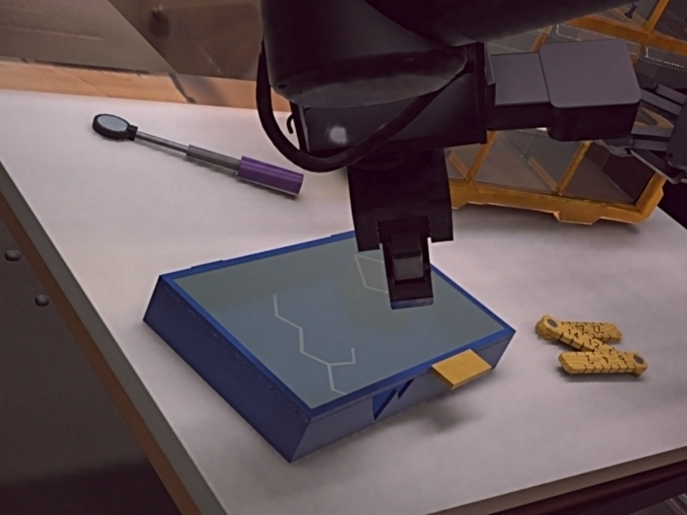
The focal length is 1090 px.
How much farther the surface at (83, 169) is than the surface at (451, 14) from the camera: 47.4 cm.
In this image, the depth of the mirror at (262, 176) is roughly 93.6 cm.
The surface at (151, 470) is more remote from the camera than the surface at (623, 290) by 43.8 cm.
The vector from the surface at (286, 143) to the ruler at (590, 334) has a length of 49.5 cm.
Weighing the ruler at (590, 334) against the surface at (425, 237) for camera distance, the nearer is the surface at (425, 237).
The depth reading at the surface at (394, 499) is 66.5 cm.
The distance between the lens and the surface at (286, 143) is 52.5 cm.
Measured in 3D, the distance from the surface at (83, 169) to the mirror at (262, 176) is 15.9 cm.
